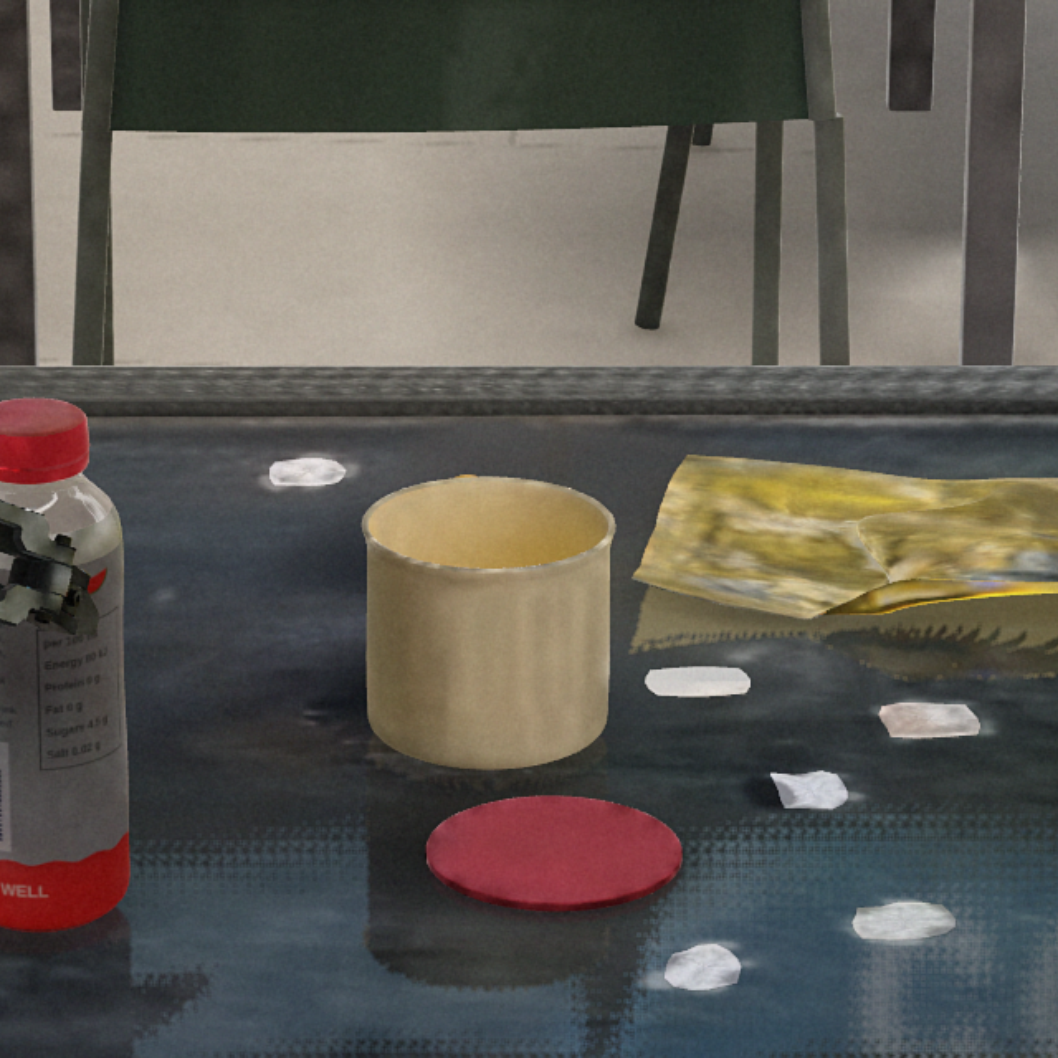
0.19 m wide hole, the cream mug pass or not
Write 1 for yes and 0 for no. 1
